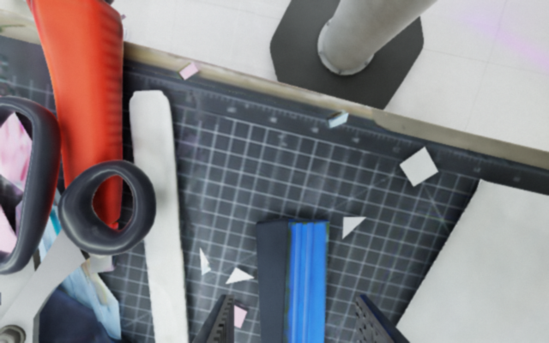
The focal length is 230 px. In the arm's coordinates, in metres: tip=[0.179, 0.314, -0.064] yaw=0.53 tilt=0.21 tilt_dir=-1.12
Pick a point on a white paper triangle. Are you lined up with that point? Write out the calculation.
White paper triangle: pixel (239, 273)
Going straight down, the gripper lands at: (290, 281)
Offset right in the image ≈ -0.032 m
Offset up in the image ≈ 0.003 m
Image right, in the arm's axes = (cos(yaw), sin(yaw)) = (cos(0.53), sin(0.53)) = (0.863, 0.506)
Image up, in the arm's axes = (-sin(yaw), cos(yaw)) = (-0.506, 0.863)
Move = offset right * image right + offset up * image up = -0.032 * (0.863, 0.506) + 0.003 * (-0.506, 0.863) = (-0.029, -0.014) m
Target = tip + move = (0.179, 0.314) + (-0.029, -0.014) = (0.150, 0.300) m
Length of the move = sqrt((-0.029)^2 + (-0.014)^2) = 0.032 m
Lined up (within 0.02 m)? 0.032 >= 0.02, so no
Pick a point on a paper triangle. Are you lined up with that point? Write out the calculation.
Paper triangle: pixel (352, 220)
Going straight down, the gripper lands at: (290, 281)
Offset right in the image ≈ 0.039 m
Offset up in the image ≈ 0.040 m
Image right, in the arm's axes = (cos(yaw), sin(yaw)) = (cos(0.53), sin(0.53)) = (0.863, 0.506)
Image up, in the arm's axes = (-sin(yaw), cos(yaw)) = (-0.506, 0.863)
Move = offset right * image right + offset up * image up = 0.039 * (0.863, 0.506) + 0.040 * (-0.506, 0.863) = (0.013, 0.054) m
Target = tip + move = (0.179, 0.314) + (0.013, 0.054) = (0.192, 0.368) m
Length of the move = sqrt(0.013^2 + 0.054^2) = 0.056 m
Lined up (within 0.02 m)? 0.056 >= 0.02, so no
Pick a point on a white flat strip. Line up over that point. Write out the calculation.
White flat strip: pixel (157, 115)
Going straight down, the gripper lands at: (290, 281)
Offset right in the image ≈ -0.077 m
Offset up in the image ≈ 0.103 m
Image right, in the arm's axes = (cos(yaw), sin(yaw)) = (cos(0.53), sin(0.53)) = (0.863, 0.506)
Image up, in the arm's axes = (-sin(yaw), cos(yaw)) = (-0.506, 0.863)
Move = offset right * image right + offset up * image up = -0.077 * (0.863, 0.506) + 0.103 * (-0.506, 0.863) = (-0.119, 0.050) m
Target = tip + move = (0.179, 0.314) + (-0.119, 0.050) = (0.060, 0.364) m
Length of the move = sqrt((-0.119)^2 + 0.050^2) = 0.129 m
Already lined up (within 0.02 m)? 0.129 >= 0.02, so no
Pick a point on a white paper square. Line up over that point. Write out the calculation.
White paper square: pixel (414, 167)
Going straight down, the gripper lands at: (290, 281)
Offset right in the image ≈ 0.073 m
Offset up in the image ≈ 0.074 m
Image right, in the arm's axes = (cos(yaw), sin(yaw)) = (cos(0.53), sin(0.53)) = (0.863, 0.506)
Image up, in the arm's axes = (-sin(yaw), cos(yaw)) = (-0.506, 0.863)
Move = offset right * image right + offset up * image up = 0.073 * (0.863, 0.506) + 0.074 * (-0.506, 0.863) = (0.026, 0.101) m
Target = tip + move = (0.179, 0.314) + (0.026, 0.101) = (0.205, 0.415) m
Length of the move = sqrt(0.026^2 + 0.101^2) = 0.104 m
Already lined up (within 0.02 m)? 0.104 >= 0.02, so no
